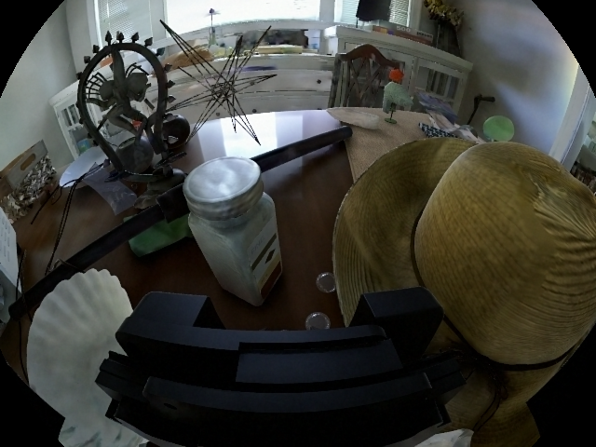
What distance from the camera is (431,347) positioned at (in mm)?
117

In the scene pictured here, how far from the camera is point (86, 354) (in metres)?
0.11

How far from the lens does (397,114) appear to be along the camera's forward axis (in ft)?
1.69

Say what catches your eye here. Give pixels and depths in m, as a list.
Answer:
- wire star ornament (167, 28): 0.139 m
- long black pole (176, 206): 0.195 m

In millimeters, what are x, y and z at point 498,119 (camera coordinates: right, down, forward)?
(300, -155, 210)

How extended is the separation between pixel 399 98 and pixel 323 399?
1.736 feet

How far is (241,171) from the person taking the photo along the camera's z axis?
11.3 centimetres

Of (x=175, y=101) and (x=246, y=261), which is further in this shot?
(x=175, y=101)

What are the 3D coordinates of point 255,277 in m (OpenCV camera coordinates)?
(-0.028, 0.035, 0.140)

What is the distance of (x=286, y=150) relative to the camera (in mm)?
284

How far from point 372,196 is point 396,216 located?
0.108 ft

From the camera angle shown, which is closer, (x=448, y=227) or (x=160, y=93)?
(x=448, y=227)

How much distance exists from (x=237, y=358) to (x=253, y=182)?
3.33 inches

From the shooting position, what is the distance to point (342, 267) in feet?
0.54

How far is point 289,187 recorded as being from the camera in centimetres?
28.0

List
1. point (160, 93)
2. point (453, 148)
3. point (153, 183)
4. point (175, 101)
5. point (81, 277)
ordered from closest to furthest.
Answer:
point (81, 277), point (160, 93), point (453, 148), point (153, 183), point (175, 101)

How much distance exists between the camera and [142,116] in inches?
7.30

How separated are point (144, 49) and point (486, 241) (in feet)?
1.02
